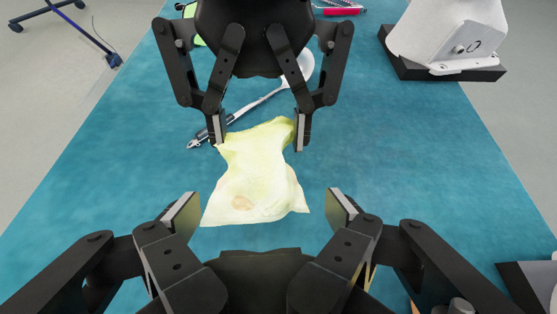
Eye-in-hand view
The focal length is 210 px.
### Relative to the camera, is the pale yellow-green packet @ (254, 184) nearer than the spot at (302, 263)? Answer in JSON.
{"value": false}

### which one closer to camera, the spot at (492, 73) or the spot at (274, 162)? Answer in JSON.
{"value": "spot at (274, 162)"}

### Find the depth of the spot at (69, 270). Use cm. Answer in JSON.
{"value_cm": 6.8}

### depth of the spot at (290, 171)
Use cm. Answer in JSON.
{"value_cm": 18.3}

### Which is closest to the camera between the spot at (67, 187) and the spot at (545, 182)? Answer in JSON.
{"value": "spot at (67, 187)"}

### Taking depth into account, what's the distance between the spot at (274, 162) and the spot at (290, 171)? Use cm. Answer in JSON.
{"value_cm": 2.7}

